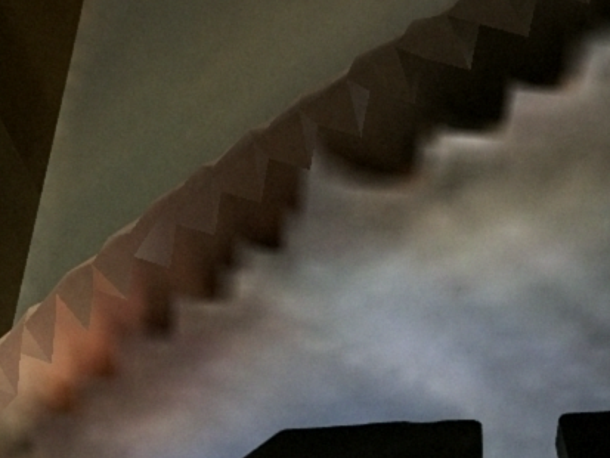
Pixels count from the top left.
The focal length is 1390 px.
Q1. Quick one: depth of the spot at <110, 152>?
A1. About 6.0 inches

Q2. Quick one: depth of the spot at <398, 79>?
A2. About 3.7 inches

Q3. Quick one: depth of the spot at <485, 50>?
A3. About 3.6 inches

Q4. Quick one: depth of the spot at <508, 96>?
A4. About 3.6 inches

